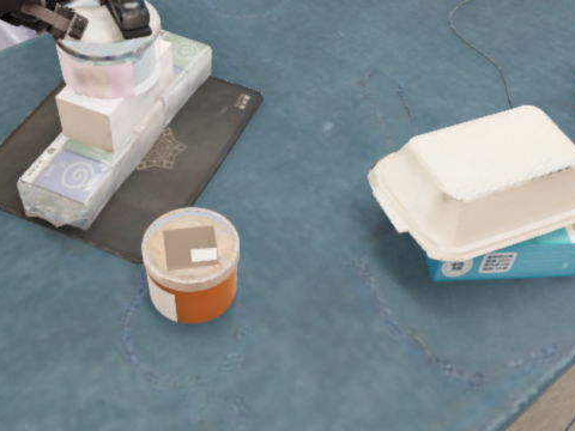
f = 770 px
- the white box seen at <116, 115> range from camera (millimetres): 745
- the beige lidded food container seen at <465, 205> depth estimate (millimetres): 650
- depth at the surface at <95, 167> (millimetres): 755
